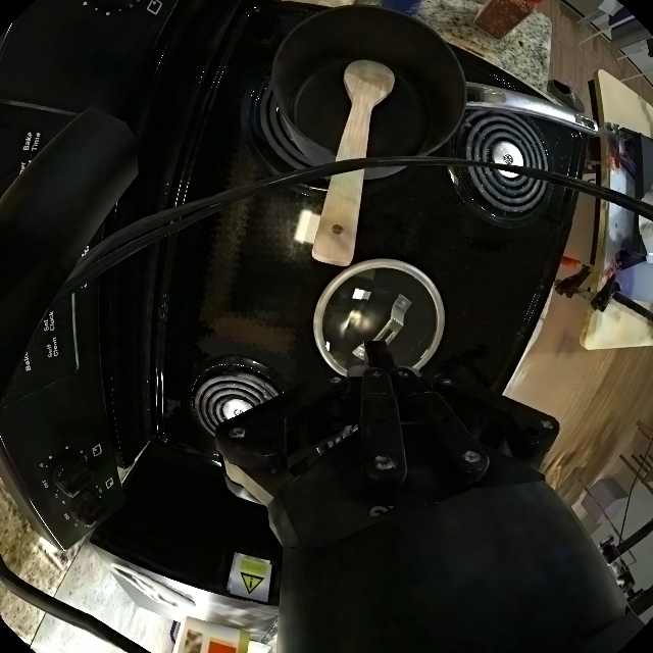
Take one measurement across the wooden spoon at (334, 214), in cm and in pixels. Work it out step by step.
Actual size: about 2.5 cm
Opposite edges: (321, 213), (358, 218)
Apparent size = sqrt((358 - 321)^2 + (218 - 213)^2) = 37 px
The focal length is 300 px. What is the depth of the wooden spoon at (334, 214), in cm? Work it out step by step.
Distance from the camera = focal length * actual size / apparent size = 300 * 2.5 / 37 = 20.3 cm
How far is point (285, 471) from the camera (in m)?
0.08
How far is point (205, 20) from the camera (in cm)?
21.4
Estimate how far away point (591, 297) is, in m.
0.47
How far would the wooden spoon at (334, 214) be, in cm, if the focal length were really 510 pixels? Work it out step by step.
Distance from the camera = focal length * actual size / apparent size = 510 * 2.5 / 37 = 34.5 cm
